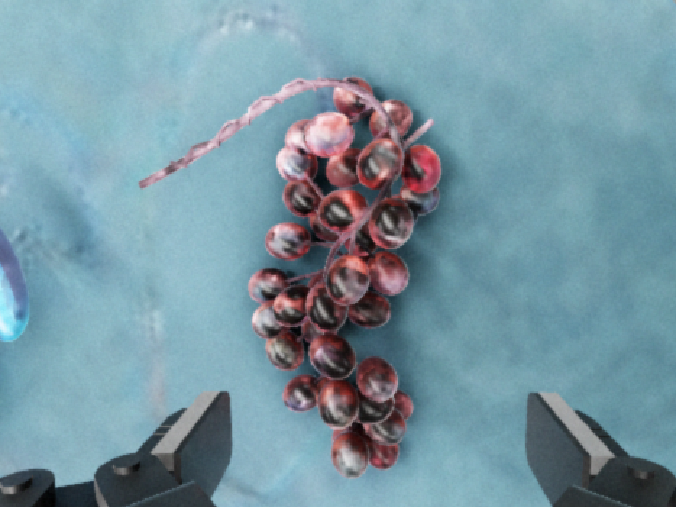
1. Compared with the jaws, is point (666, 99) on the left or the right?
right
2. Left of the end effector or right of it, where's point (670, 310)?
right
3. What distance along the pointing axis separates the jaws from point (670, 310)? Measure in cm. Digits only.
7.3
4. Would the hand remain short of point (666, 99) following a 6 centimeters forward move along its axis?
yes
